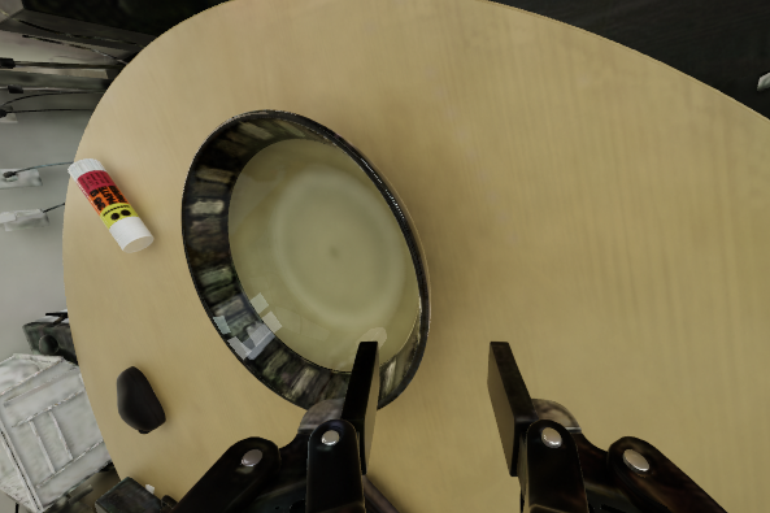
Question: sideways move needed to align with the glue stick at (94, 173), in centimeters? Round it. Tell me briefly.
Answer: 36 cm left, more or less.

Question: Tell me how to nudge the arm so it's aiming right at the bowl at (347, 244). (Unit: centimeters) Round it. Answer in a sentence.
Answer: Translate 6 cm left and 0 cm up.

Question: How far should the hand move laterally to line up with the point at (277, 250), in centimeters? Round it. Tell me briefly.
Answer: Around 12 cm left.

Question: How far apart sideways are the gripper tips and the point at (721, 257), and in what direction, in centimeters? Round it. Tell me briefly.
Answer: 14 cm right to line up with the point at (721, 257).

